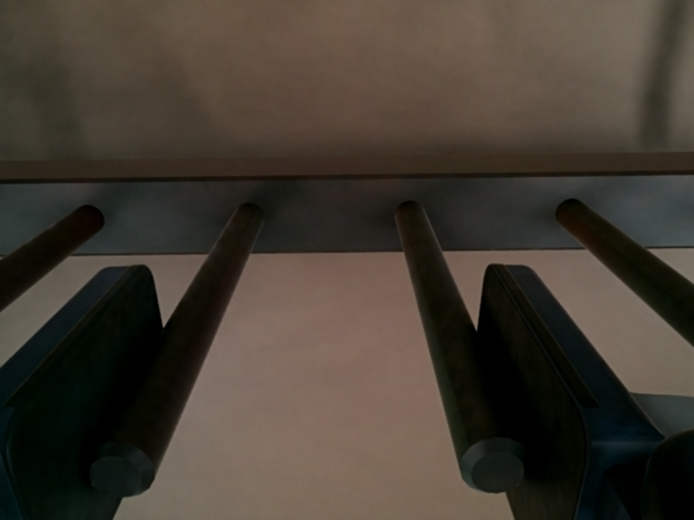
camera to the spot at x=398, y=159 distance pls 15.1 centimeters
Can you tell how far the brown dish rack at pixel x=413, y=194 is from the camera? 13.7 centimeters
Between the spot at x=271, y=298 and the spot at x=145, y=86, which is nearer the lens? the spot at x=145, y=86
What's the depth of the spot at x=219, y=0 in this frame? 16.2 centimeters
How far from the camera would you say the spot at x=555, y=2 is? 16.3 centimeters
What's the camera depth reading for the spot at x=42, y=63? 16.8 centimeters
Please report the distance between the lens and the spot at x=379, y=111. 17.4 centimeters
